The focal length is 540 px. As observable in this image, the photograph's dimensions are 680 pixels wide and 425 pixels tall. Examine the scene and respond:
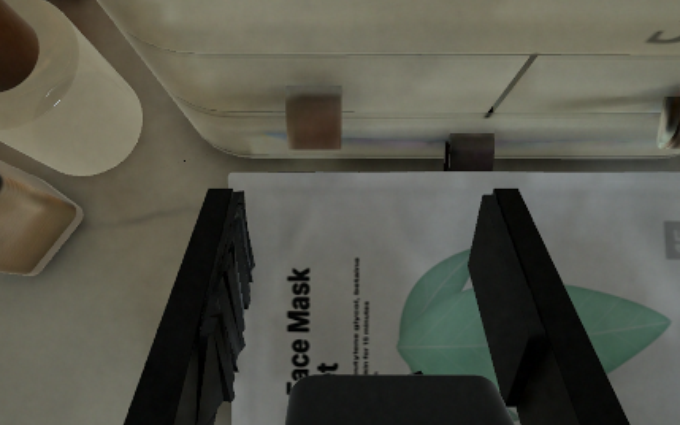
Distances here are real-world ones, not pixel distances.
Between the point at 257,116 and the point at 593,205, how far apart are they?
12.9 centimetres

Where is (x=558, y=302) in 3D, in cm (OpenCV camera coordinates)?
(4.5, 1.8, 11.2)

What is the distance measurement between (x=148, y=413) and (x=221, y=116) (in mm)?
130

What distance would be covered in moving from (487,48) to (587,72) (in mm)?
37

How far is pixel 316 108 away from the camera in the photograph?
0.172 meters

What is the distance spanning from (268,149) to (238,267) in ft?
0.374

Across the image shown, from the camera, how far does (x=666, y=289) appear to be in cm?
19.6

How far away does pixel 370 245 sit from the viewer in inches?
7.97

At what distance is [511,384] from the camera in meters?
0.118

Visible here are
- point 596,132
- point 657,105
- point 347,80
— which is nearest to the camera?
point 347,80

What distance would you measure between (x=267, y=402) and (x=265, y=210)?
0.241 feet

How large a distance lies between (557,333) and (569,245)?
0.352ft

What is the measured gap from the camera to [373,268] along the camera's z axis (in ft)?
0.666

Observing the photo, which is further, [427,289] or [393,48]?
[427,289]

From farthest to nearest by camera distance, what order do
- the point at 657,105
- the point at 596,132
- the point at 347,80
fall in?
the point at 596,132 → the point at 657,105 → the point at 347,80

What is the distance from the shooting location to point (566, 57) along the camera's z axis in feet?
0.505

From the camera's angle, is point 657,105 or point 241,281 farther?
point 657,105

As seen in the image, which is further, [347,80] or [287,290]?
[287,290]

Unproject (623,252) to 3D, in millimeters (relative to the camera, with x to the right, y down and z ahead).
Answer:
(105, 15, 200)

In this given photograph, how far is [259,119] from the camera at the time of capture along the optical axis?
0.204 meters

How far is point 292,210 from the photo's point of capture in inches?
7.97

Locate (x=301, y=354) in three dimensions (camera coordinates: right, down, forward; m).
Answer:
(-0.014, 0.054, 0.206)

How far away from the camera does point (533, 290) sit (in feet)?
0.374
